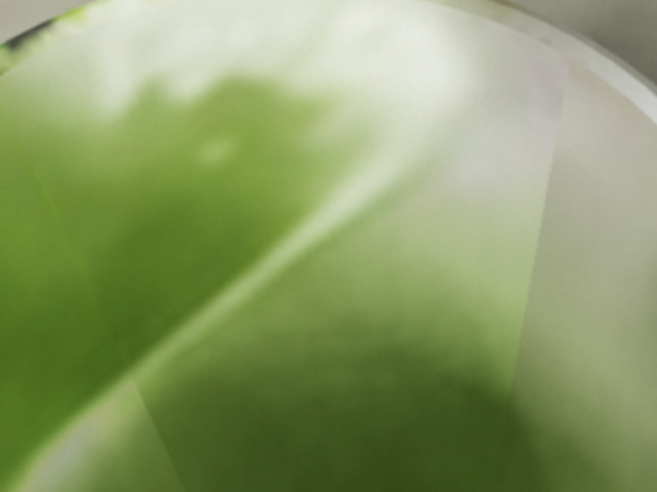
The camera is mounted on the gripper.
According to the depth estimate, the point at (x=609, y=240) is twelve centimetres from the camera.
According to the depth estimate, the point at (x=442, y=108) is thirteen centimetres from the camera.
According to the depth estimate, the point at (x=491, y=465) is seventeen centimetres from the camera.
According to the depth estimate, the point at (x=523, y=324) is fourteen centimetres from the camera.
